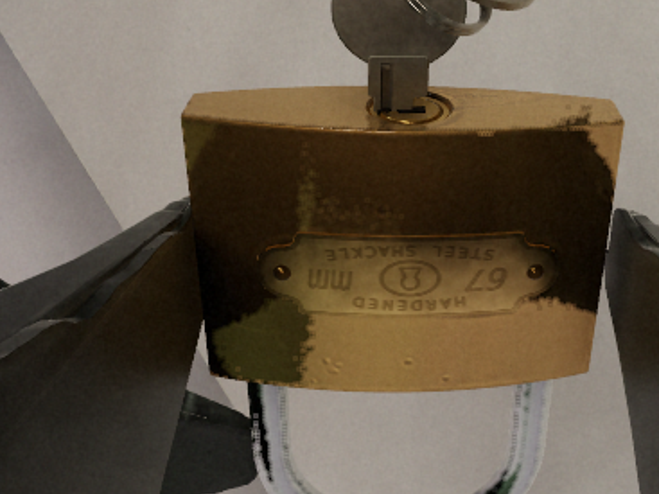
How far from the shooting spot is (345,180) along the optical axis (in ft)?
0.406

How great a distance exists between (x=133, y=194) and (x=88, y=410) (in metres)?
0.584

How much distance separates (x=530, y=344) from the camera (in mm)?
141

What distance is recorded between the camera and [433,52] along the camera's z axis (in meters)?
0.120

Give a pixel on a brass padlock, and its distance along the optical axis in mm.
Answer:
(367, 291), 134 mm

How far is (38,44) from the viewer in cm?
70.6

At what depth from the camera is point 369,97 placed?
12.8 cm

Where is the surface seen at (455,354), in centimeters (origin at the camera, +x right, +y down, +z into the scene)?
(2.2, 1.8, 14.1)

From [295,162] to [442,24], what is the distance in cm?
3.0

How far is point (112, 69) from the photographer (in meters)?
0.614

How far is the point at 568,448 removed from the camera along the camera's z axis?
0.384m

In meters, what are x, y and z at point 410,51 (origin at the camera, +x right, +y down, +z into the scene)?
(0.012, -0.029, 0.120)

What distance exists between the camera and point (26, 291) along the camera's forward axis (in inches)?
3.94
